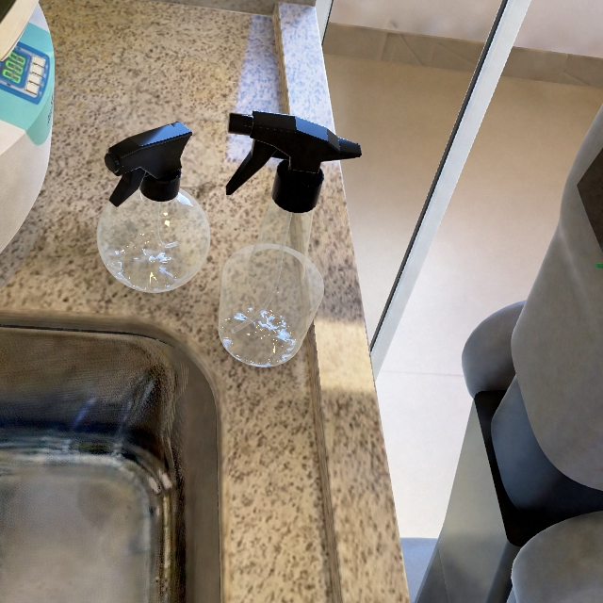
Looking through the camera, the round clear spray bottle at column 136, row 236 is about 0.778 m away.
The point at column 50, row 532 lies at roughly 0.867 m from the camera.
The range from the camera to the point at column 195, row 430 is 0.863 m.
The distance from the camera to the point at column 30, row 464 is 0.905 m.
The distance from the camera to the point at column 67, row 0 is 1.111 m.
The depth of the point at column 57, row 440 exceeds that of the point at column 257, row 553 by 0.223 m.
